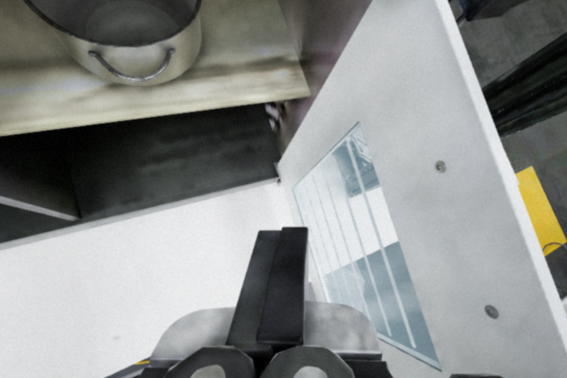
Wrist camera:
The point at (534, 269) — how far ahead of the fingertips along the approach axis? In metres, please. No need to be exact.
Something like 0.03 metres.
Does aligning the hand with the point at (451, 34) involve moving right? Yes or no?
Yes.
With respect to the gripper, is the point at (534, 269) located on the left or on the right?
That's right.
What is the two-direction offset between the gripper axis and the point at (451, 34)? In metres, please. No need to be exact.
The gripper should go 0.07 metres to the right and 0.07 metres up.
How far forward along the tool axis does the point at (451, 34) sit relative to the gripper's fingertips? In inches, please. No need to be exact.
Roughly 3 inches.
